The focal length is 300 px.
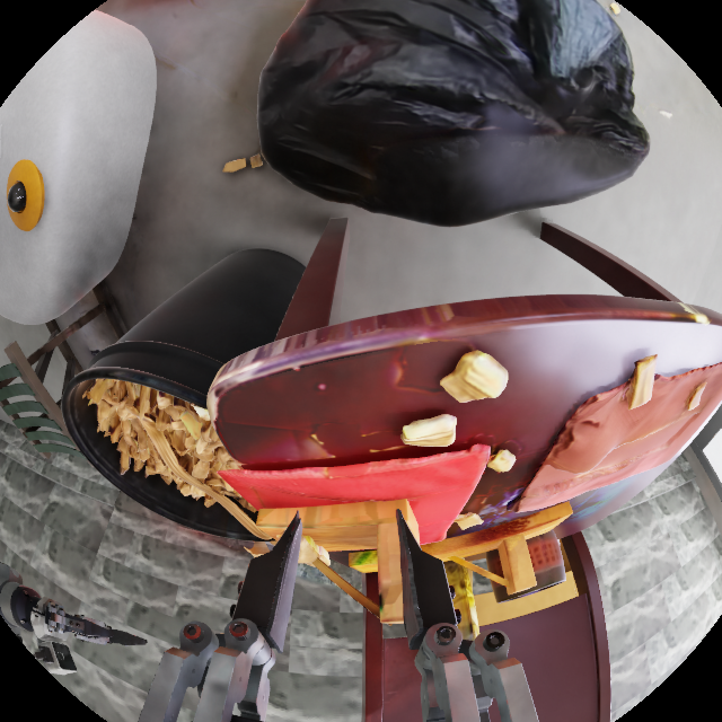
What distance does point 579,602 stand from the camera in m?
0.27

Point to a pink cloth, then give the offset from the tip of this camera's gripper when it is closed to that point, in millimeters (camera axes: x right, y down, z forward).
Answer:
(641, 441), offset (234, 0, 47)

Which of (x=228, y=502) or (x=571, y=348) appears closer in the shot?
(x=571, y=348)

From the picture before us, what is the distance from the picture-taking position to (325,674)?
1.817 ft

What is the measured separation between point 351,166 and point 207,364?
0.29m

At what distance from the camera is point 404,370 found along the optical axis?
0.390 ft

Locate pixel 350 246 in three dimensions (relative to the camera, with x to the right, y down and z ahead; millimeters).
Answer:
(-19, -201, 507)

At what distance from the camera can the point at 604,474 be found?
0.19 metres

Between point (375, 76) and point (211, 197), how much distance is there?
378mm

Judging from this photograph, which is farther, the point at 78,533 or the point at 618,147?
the point at 78,533

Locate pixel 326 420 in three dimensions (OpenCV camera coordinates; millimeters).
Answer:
(-16, 27, 138)

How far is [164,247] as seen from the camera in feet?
1.60

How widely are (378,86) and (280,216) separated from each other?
317 mm

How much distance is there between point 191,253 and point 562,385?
0.61 metres

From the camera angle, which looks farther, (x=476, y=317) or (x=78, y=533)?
(x=78, y=533)

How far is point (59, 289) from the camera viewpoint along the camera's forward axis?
0.28m

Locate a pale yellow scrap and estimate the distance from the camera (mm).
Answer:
(636,392), 119 mm

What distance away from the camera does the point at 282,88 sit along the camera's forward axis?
0.802ft

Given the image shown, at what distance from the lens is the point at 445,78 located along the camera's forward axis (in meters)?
0.18

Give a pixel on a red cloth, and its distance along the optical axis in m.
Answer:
(413, 481), 0.161 m
